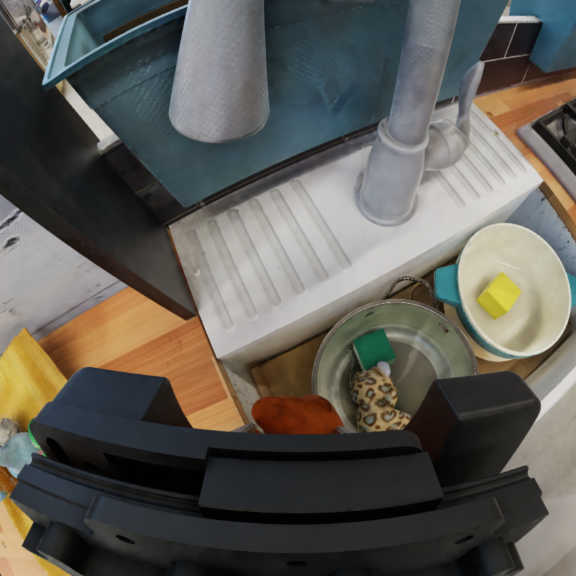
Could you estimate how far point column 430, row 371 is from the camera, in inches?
Its depth is about 11 inches.
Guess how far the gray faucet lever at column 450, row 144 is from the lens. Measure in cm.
Approximately 17 centimeters.
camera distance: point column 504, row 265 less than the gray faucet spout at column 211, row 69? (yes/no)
no
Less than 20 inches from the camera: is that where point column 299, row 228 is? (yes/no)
yes
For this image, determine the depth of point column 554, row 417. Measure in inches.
Maybe 24 inches.
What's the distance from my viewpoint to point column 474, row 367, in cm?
Approximately 21 centimeters.
